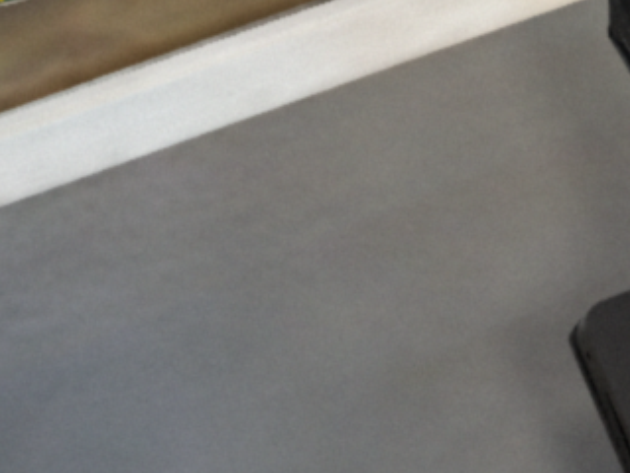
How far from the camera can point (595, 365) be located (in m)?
1.262

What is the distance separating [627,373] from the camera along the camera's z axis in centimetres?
125.6

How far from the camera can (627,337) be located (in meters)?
1.258

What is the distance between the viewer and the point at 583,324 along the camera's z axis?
1.260 m

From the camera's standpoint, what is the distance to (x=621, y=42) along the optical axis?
1285 mm
